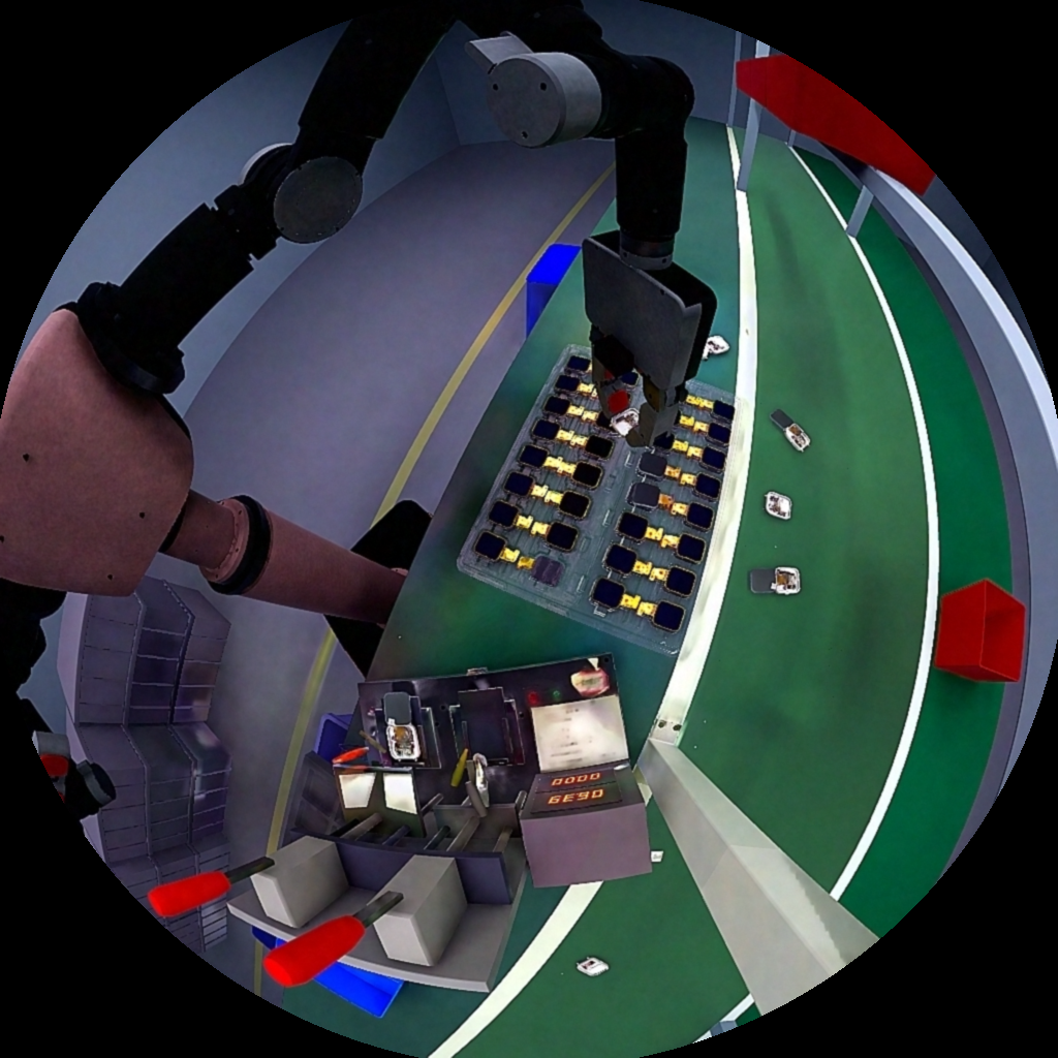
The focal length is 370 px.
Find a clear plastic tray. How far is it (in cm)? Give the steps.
Location: (547, 566)
Edges: (509, 451), (721, 533)
Apparent size = √((721 - 509)² + (533 - 451)²) = 227 px
Real size ≈ 33.4 cm
Distance = focal length · real size / apparent size = 370 · 33.4 / 227 = 54.4 cm
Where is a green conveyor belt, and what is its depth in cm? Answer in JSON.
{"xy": [880, 540], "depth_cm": 44.0}
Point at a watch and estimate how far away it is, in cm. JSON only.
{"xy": [397, 705], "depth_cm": 38.3}
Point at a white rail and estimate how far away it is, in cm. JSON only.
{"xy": [745, 384], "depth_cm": 55.8}
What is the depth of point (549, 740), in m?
0.36
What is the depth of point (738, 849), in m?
0.13
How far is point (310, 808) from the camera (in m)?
0.42
